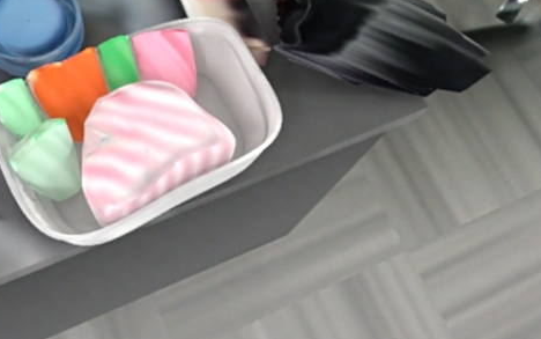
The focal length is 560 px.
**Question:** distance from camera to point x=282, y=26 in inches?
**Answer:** Approximately 21.1 in.

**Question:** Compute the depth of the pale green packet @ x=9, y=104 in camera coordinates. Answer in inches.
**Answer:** Approximately 15.4 in.

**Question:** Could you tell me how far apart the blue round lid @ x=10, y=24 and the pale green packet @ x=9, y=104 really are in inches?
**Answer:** Approximately 4.8 in.

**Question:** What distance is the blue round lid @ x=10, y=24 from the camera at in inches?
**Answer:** Approximately 18.7 in.

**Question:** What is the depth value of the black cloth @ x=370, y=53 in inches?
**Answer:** Approximately 20.1 in.

